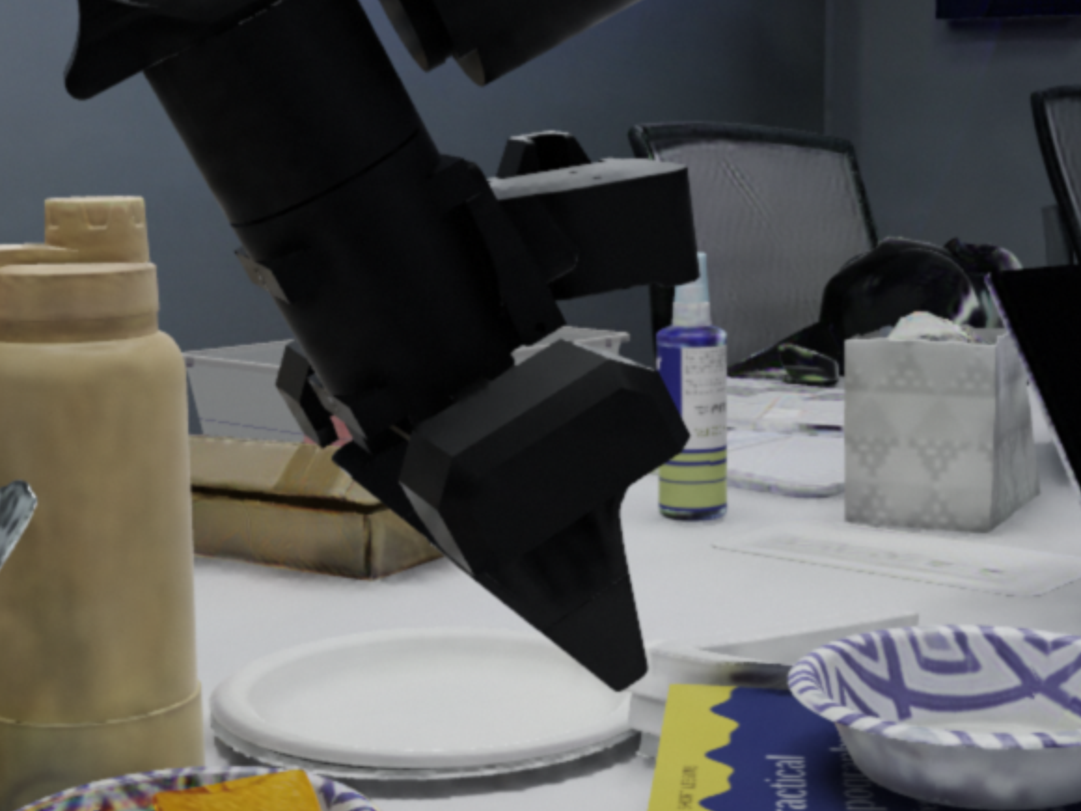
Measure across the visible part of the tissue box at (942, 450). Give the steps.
True size ≈ 13.4 cm
Opposite edges: (942, 341), (942, 529)
Apparent size = 529 - 341 = 188 px
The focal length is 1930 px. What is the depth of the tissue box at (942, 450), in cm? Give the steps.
Depth = focal length * true size / apparent size = 1930 * 13.4 / 188 = 137.6 cm
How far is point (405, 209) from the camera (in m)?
0.488
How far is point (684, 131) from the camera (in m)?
2.266
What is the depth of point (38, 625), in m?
0.783
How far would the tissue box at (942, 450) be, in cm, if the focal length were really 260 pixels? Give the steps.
Depth = focal length * true size / apparent size = 260 * 13.4 / 188 = 18.5 cm
